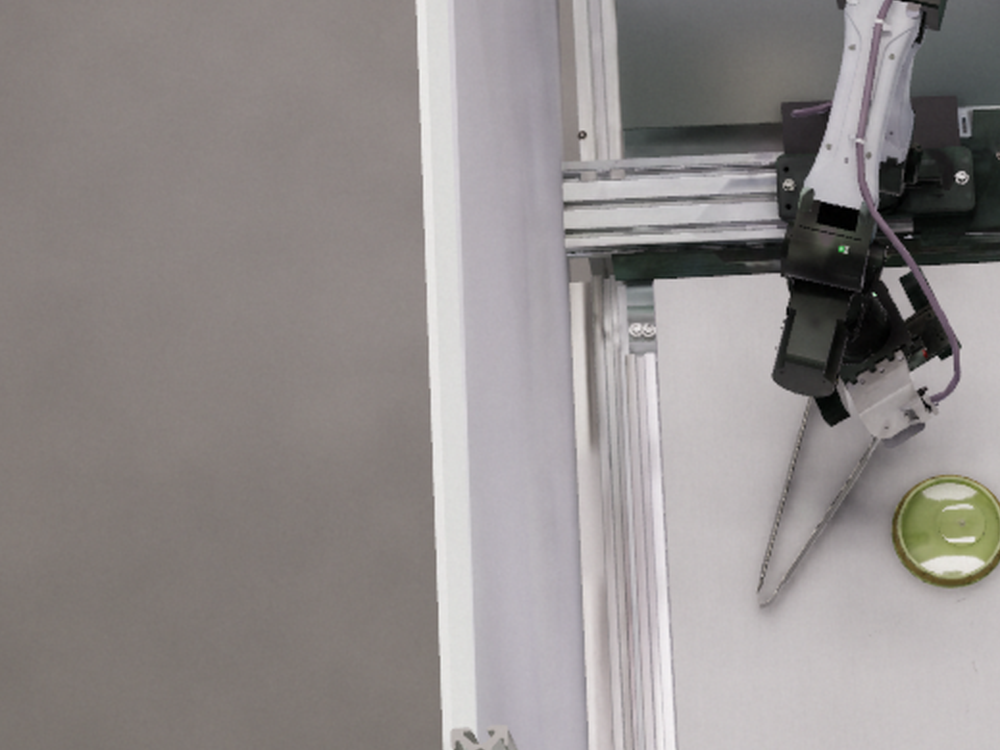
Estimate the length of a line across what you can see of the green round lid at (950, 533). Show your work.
Physical span ≈ 11.2 cm
Opposite edges: (950, 475), (950, 587)
Span in pixels = 587 − 475 = 112 px
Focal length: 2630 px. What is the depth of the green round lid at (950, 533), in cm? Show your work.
Distance = focal length × physical span ÷ span in pixels = 2630 × 11.2 ÷ 112 = 263.0 cm
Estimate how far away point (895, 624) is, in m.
2.545
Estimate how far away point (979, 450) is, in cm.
258.8
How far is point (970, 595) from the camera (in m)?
2.555
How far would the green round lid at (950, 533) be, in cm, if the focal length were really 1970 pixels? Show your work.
Distance = focal length × physical span ÷ span in pixels = 1970 × 11.2 ÷ 112 = 197.0 cm
